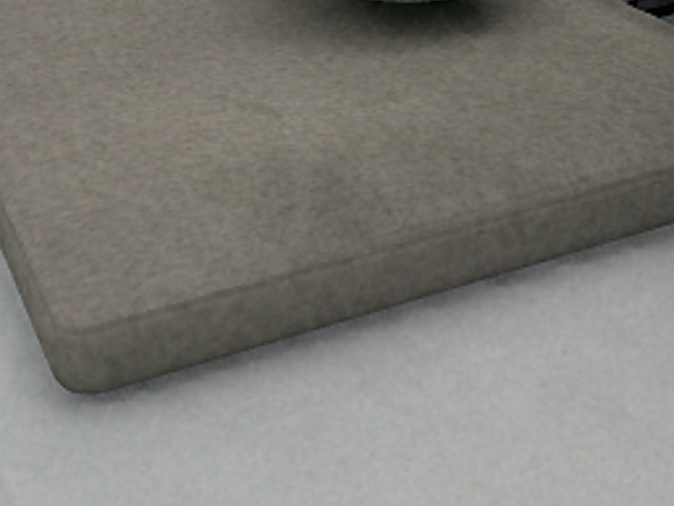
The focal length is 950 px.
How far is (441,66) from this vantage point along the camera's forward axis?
690 millimetres

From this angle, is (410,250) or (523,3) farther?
(523,3)

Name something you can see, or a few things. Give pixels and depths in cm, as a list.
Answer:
- grey-beige rectangular slab [436,150]: 58.9 cm

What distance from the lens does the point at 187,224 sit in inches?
20.50

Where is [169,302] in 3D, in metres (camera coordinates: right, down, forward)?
(-0.084, 0.025, 0.472)

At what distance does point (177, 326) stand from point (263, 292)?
1.92 inches

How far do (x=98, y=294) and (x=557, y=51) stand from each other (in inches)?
15.37

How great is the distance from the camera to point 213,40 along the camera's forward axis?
2.419 feet

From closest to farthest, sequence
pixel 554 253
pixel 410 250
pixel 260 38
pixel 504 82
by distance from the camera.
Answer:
pixel 410 250
pixel 554 253
pixel 504 82
pixel 260 38

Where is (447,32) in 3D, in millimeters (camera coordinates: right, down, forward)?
(76, -156, 740)

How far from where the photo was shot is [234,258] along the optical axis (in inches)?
19.59

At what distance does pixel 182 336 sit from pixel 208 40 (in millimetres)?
329

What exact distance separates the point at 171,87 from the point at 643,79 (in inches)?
12.12

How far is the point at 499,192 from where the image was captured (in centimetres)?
55.6

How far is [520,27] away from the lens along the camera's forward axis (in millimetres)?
745

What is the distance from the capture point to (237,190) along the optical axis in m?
0.551

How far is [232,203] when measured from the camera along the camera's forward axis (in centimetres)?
53.9

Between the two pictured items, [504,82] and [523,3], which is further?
[523,3]
